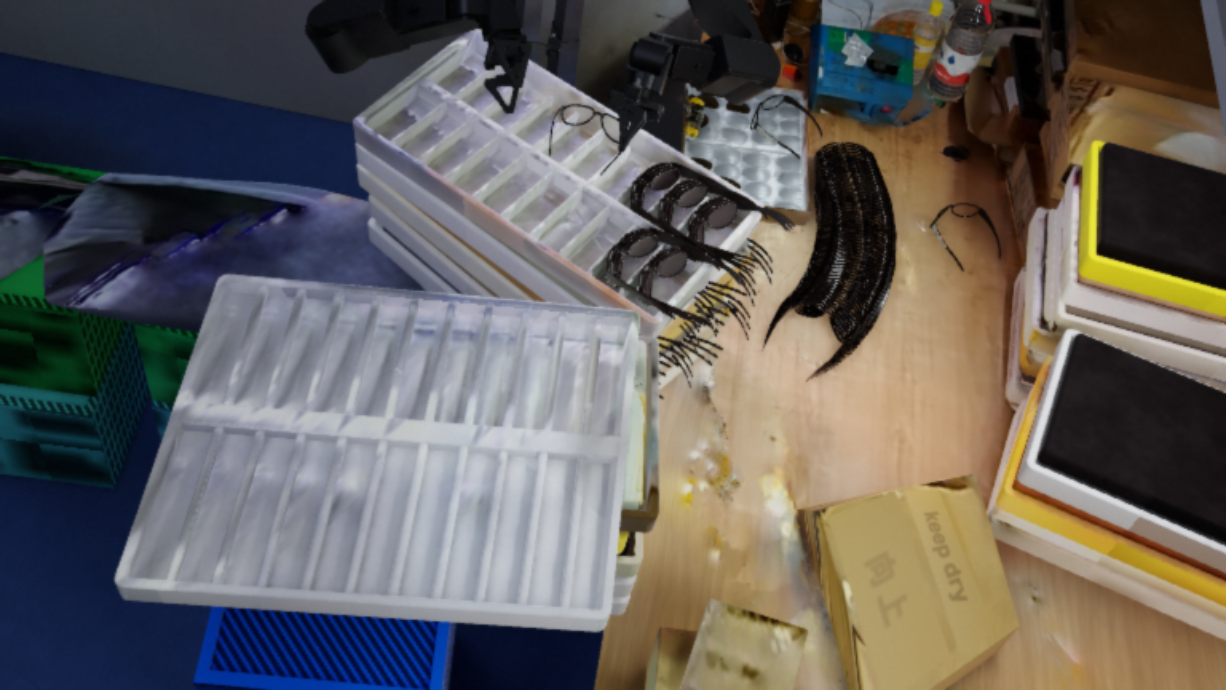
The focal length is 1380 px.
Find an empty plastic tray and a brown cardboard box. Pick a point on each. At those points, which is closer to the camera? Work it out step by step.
Empty plastic tray: at (312, 494), depth ≈ 204.4 cm
Brown cardboard box: at (933, 580), depth ≈ 245.9 cm
Compare the depths: 204.4 < 245.9
Closer to the camera: empty plastic tray
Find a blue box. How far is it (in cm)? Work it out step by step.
Position in the image: (870, 79)
Edges: (808, 67), (912, 81)
Size in the image = sqrt((912 - 808)^2 + (81 - 67)^2) = 105 px
True size ≈ 25.4 cm
Distance = focal length * true size / size in the image = 1380 * 25.4 / 105 = 333.8 cm
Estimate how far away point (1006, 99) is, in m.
3.245
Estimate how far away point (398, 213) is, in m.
2.716
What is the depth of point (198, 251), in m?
2.835
